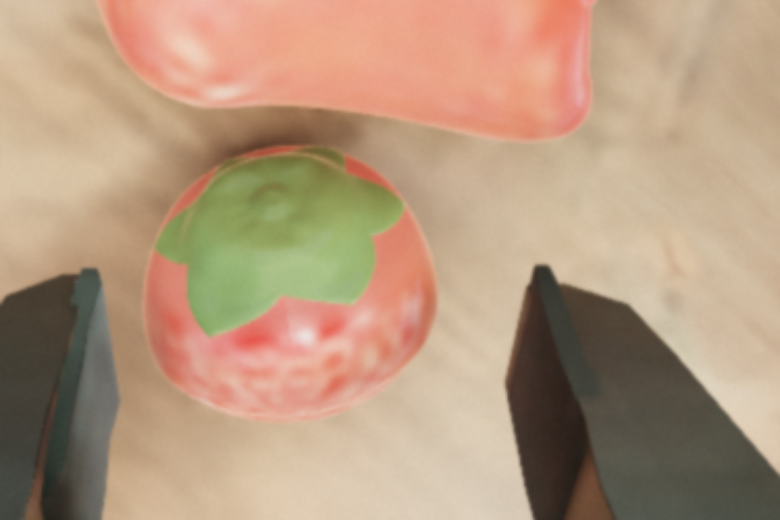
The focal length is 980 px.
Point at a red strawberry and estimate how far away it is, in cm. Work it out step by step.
Location: (338, 248)
Endpoints: (144, 283), (436, 283)
Apparent span = 436 - 144 = 292 px
Actual span ≈ 3.8 cm
Depth = focal length × actual span / apparent span = 980 × 3.8 / 292 = 12.8 cm
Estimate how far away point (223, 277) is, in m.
0.124
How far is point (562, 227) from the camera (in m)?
0.159
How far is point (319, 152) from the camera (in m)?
0.139
